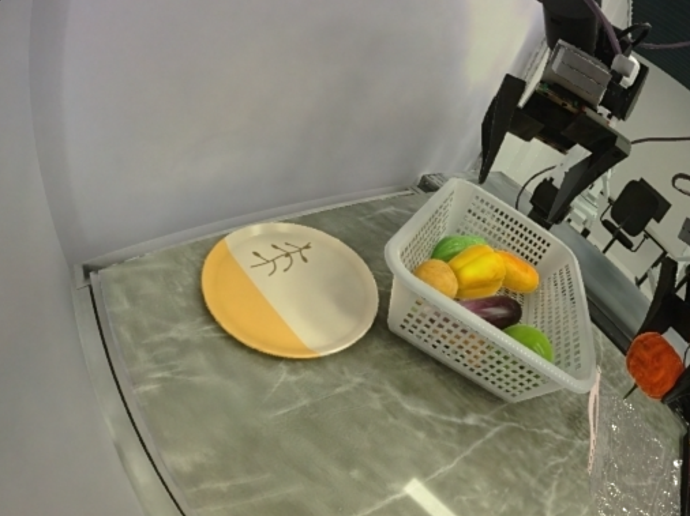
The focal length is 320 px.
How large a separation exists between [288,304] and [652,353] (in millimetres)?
396

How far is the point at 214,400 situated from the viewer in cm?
24.3

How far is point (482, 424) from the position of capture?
29.0 centimetres

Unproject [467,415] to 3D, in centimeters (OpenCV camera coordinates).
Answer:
(13.0, 17.1, 29.5)

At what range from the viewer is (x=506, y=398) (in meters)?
0.313

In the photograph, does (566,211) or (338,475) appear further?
(566,211)

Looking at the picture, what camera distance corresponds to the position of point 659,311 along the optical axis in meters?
0.228

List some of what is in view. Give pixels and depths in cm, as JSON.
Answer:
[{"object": "clear plastic bag", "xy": [638, 511], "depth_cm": 19.6}, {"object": "red orange vegetable", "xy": [647, 349], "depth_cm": 20.7}, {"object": "white plastic basket", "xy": [460, 194], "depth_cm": 52.6}]

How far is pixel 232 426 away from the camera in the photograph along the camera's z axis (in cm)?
23.0

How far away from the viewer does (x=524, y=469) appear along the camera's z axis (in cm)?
25.2

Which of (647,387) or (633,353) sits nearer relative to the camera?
(647,387)

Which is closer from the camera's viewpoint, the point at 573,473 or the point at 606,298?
the point at 573,473

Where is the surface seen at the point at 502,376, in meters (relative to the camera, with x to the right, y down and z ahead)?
(0.166, 0.126, 0.291)

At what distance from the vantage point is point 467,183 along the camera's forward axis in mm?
519

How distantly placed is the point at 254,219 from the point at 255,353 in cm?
26.0

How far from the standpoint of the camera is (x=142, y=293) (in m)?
0.298

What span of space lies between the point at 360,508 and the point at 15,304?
0.929ft

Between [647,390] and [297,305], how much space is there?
1.296 feet
